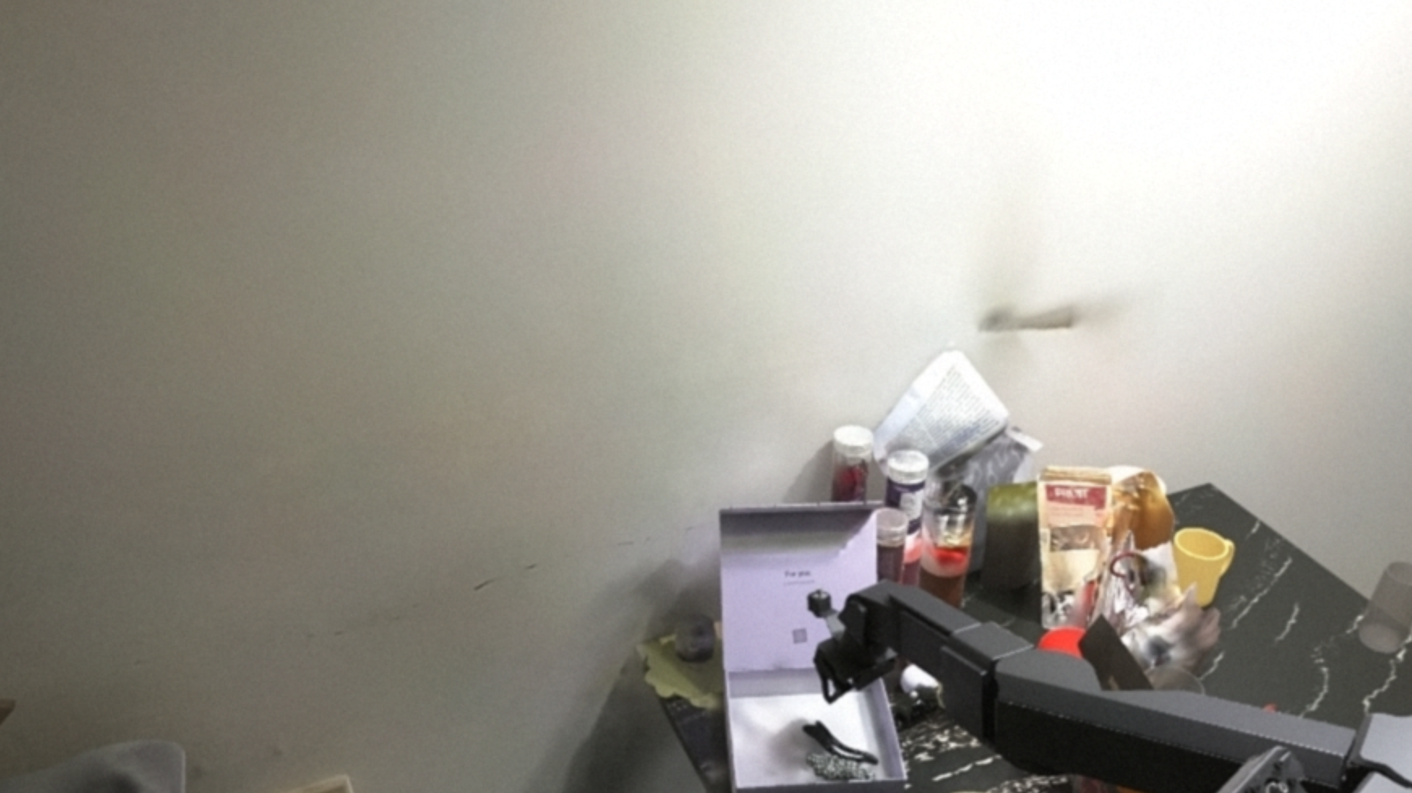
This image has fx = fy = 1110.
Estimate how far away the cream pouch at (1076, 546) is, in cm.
173.7
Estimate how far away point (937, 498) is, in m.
1.693
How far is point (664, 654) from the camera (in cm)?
171.6
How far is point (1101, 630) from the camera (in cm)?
139.5
